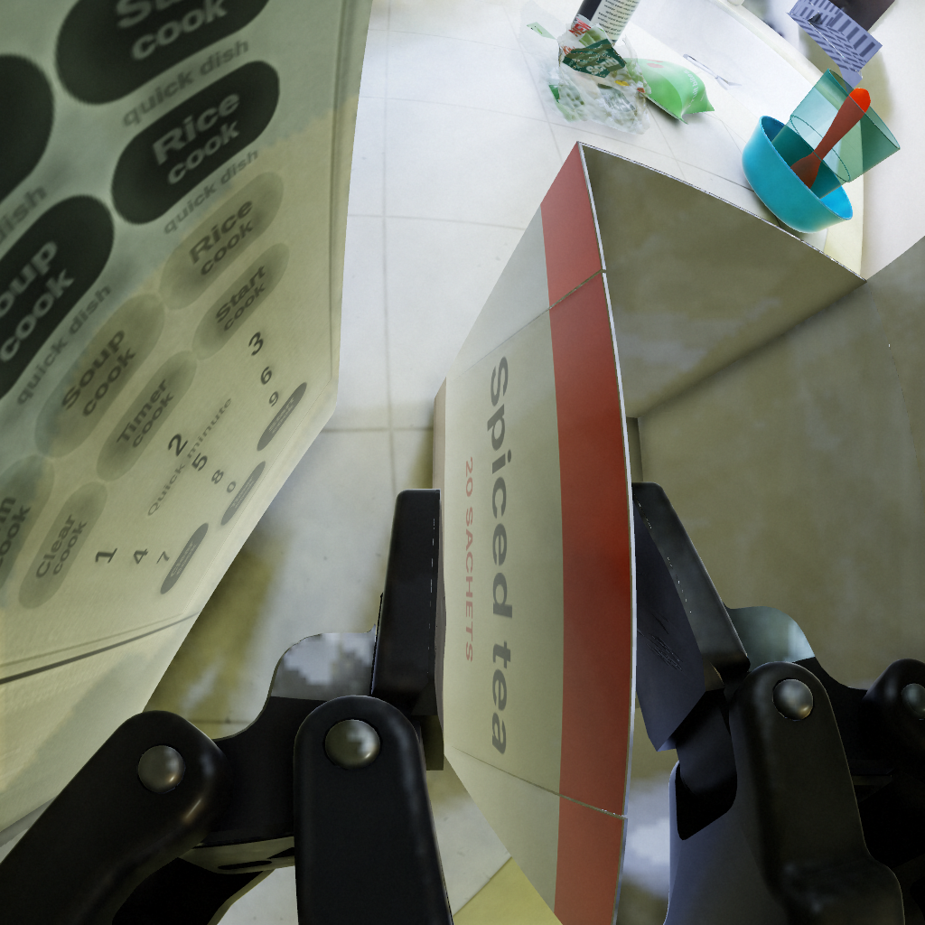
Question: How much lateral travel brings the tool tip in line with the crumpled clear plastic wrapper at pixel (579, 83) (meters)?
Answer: 0.073 m to the right

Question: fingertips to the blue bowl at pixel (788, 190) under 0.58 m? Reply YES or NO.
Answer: YES

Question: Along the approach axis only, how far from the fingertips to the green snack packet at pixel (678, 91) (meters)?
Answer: around 0.360 m

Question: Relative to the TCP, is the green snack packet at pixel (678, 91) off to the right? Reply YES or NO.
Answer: YES

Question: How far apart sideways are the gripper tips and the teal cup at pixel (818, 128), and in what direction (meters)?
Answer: 0.264 m to the right

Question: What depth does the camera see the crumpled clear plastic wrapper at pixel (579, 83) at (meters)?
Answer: around 0.258 m

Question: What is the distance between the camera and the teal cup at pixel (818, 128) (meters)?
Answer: around 0.228 m

